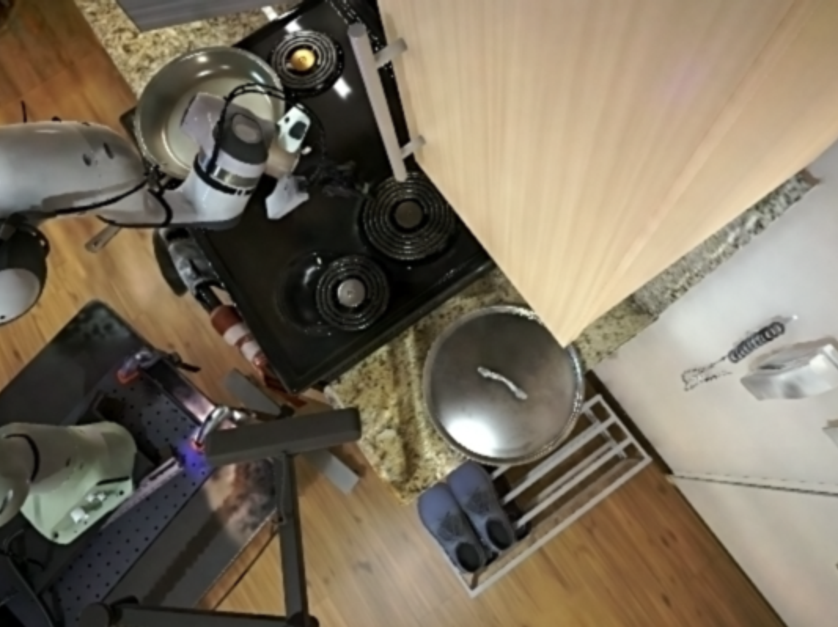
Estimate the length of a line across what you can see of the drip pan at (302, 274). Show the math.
True size ≈ 17.5 cm
Opposite edges: (307, 334), (310, 249)
Size in pixels = √((310 − 307)² + (334 − 249)²) = 85 px
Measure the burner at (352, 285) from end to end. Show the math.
True size ≈ 14.8 cm
Opposite edges: (352, 256), (352, 329)
Size in pixels = 329 − 256 = 73 px
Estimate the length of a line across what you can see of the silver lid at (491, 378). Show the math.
True size ≈ 31.4 cm
Opposite edges: (439, 334), (564, 439)
Size in pixels = √((564 − 439)² + (439 − 334)²) = 163 px
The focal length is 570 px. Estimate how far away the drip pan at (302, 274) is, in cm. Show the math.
Distance = focal length × true size ÷ size in pixels = 570 × 17.5 ÷ 85 = 117.4 cm
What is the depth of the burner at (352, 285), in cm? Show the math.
Distance = focal length × true size ÷ size in pixels = 570 × 14.8 ÷ 73 = 115.6 cm
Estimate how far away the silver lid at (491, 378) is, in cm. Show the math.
Distance = focal length × true size ÷ size in pixels = 570 × 31.4 ÷ 163 = 109.8 cm
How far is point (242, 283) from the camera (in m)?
1.158
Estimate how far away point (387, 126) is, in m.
0.467
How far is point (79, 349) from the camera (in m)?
1.189
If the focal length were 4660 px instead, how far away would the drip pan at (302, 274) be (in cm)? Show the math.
Distance = focal length × true size ÷ size in pixels = 4660 × 17.5 ÷ 85 = 959.4 cm
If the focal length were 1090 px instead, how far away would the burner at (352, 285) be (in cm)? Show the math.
Distance = focal length × true size ÷ size in pixels = 1090 × 14.8 ÷ 73 = 221.0 cm
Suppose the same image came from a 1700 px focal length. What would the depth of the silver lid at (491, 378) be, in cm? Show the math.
Distance = focal length × true size ÷ size in pixels = 1700 × 31.4 ÷ 163 = 327.5 cm
